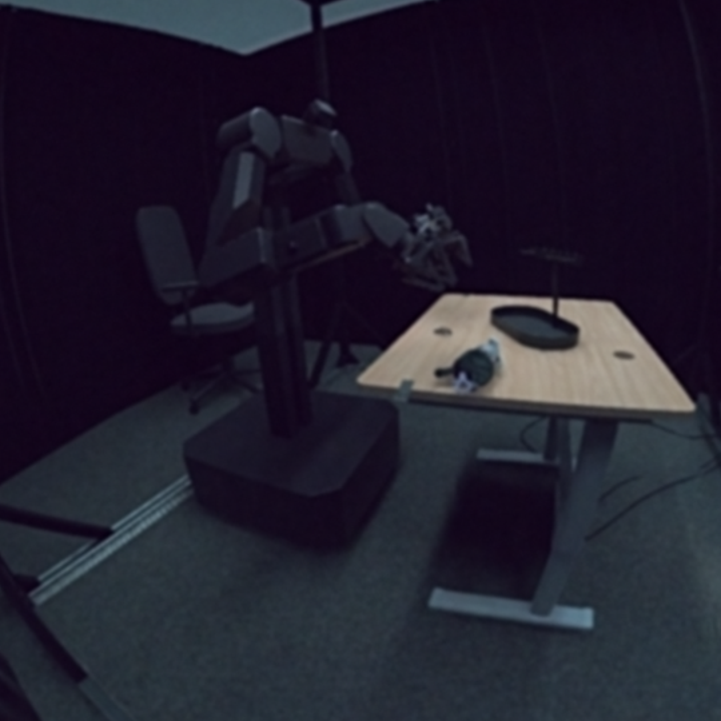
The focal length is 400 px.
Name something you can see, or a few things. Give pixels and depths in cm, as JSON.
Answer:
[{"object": "dark green peg stand", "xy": [510, 321], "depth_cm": 99.4}]

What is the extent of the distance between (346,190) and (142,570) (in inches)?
54.05

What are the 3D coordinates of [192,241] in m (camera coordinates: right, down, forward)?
(-1.098, -0.777, 2.370)

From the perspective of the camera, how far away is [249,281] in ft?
2.338

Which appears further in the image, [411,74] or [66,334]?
[411,74]

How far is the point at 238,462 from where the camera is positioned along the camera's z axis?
114.5cm

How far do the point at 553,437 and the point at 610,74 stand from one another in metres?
1.855

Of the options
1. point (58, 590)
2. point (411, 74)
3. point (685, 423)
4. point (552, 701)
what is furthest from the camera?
point (411, 74)

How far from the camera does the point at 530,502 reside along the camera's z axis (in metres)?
1.220

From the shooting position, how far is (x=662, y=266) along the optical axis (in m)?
1.628

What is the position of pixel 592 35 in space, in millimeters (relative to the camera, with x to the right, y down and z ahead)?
(1243, -1652, 1325)

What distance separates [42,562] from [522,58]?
3.210m

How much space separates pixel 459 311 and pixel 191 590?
1.126m

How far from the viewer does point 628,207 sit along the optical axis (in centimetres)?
166.1

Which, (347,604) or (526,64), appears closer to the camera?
(347,604)

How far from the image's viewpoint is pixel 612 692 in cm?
54.5

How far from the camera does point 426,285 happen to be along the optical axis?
2.419ft

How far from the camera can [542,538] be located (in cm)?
105.8
